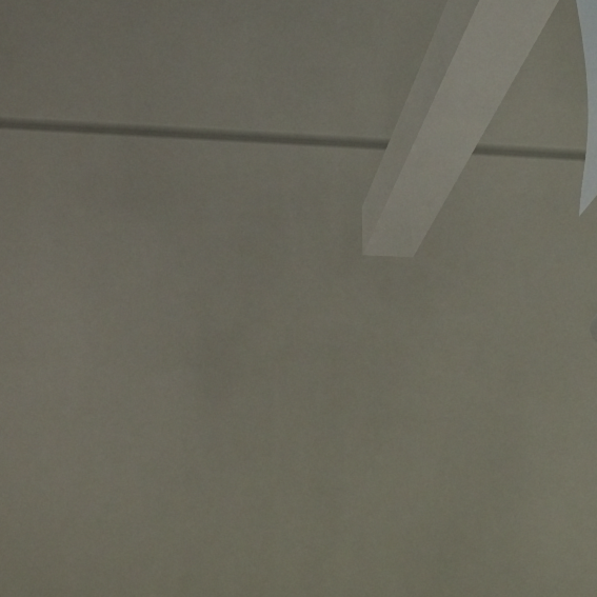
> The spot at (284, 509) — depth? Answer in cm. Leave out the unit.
70.8
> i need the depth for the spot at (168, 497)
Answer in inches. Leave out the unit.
27.7
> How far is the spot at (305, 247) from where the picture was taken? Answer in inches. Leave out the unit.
29.8
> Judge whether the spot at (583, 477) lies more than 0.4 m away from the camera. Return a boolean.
True
